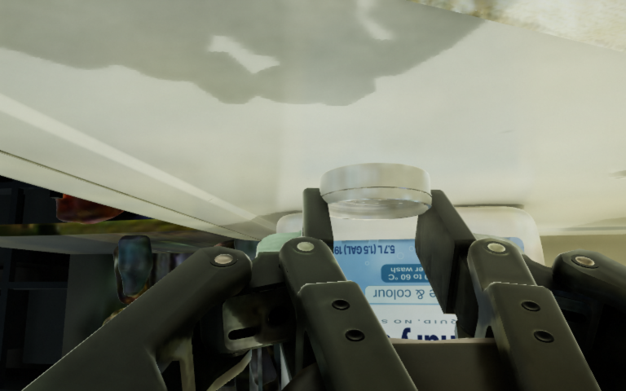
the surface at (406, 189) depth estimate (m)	0.149
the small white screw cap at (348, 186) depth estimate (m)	0.150
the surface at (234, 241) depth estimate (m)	1.004
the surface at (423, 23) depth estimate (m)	0.141
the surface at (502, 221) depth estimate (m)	0.400
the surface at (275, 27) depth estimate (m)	0.143
